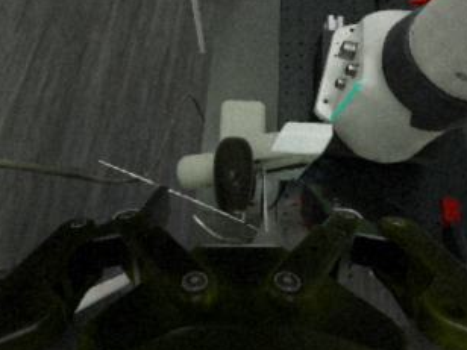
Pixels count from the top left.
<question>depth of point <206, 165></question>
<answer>Point <206, 165> lies at roughly 23.1 centimetres from the camera.</answer>
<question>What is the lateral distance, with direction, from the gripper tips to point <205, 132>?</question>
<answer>The off-center distance of point <205, 132> from the gripper centerline is 4.7 centimetres left.</answer>
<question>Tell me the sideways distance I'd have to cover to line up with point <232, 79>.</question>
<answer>Laterally, point <232, 79> lies away from the gripper tips by 0.1 centimetres left.</answer>
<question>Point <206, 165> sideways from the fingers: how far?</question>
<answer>The left/right displacement of point <206, 165> relative to the tool tip is 2.7 centimetres left.</answer>
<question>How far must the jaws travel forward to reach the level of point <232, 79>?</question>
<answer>The fingertips would draw level with point <232, 79> after a forward move of 29.5 centimetres.</answer>
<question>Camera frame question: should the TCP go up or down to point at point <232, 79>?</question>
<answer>To point straight at point <232, 79>, the robot's hand shifts in its camera picture up.</answer>
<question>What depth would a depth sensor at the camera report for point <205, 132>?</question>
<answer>The distance between the lens and point <205, 132> is 40.0 centimetres.</answer>
